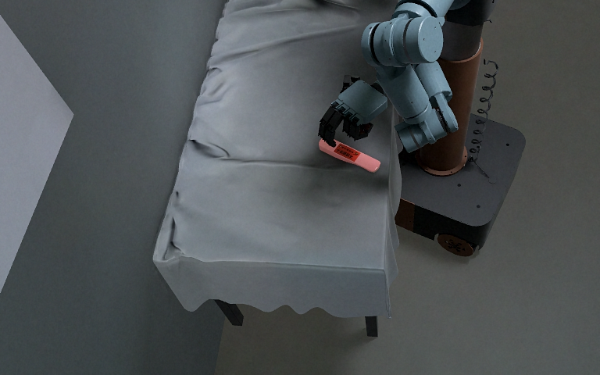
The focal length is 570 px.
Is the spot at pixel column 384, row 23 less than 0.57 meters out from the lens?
Nope.

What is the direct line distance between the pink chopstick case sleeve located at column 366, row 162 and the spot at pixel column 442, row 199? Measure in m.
0.57 meters.

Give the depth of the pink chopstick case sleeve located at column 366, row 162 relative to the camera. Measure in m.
1.61 meters.

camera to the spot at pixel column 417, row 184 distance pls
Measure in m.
2.11 meters.

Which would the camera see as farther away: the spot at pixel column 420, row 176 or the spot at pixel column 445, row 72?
The spot at pixel column 420, row 176.

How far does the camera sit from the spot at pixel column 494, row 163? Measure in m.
2.11 meters.

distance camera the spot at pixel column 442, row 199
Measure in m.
2.06 meters.

